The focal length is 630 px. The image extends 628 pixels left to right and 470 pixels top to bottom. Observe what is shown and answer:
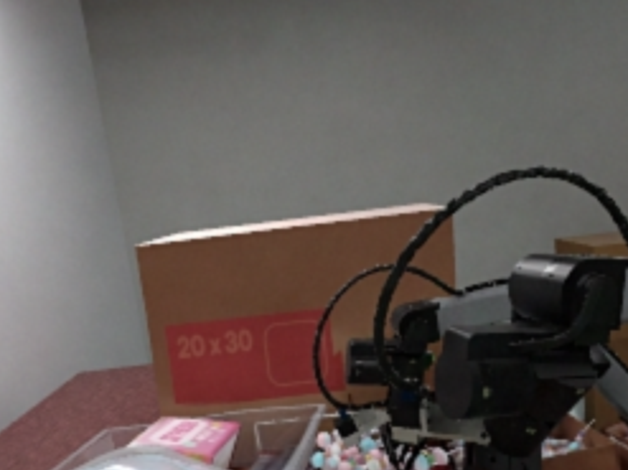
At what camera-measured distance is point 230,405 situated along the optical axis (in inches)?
55.05

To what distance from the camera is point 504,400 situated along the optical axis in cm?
44.9

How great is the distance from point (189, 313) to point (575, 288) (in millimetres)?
1067

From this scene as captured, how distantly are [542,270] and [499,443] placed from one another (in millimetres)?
160

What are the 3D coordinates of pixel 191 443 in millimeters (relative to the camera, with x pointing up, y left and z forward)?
(-428, 235, 1219)

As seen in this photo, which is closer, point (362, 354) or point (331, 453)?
point (362, 354)

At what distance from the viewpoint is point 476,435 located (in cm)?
52.5

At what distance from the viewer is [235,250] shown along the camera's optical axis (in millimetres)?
1406

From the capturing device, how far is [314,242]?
140.1 centimetres

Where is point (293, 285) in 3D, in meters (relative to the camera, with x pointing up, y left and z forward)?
(-0.130, 0.035, 1.399)

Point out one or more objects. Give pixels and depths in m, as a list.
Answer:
- clear tub (286,430): 1.340 m

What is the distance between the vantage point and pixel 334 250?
1.398 m

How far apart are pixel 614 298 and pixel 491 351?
0.102 m

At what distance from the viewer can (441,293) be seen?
138.5 centimetres

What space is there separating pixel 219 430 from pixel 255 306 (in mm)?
284

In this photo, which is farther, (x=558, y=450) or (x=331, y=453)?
(x=558, y=450)

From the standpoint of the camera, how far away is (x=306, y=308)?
1396 millimetres
